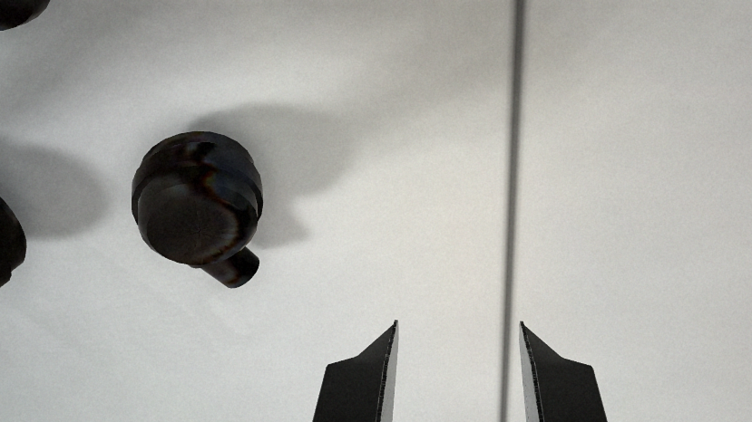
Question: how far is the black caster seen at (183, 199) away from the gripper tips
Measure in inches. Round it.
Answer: 5 in.

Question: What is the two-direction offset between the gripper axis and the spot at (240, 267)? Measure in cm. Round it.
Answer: Left 8 cm, then down 3 cm.

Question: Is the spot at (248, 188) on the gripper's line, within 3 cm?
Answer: No.

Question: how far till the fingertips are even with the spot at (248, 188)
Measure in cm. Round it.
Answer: 9 cm.

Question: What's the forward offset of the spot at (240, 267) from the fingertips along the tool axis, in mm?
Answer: 111 mm.

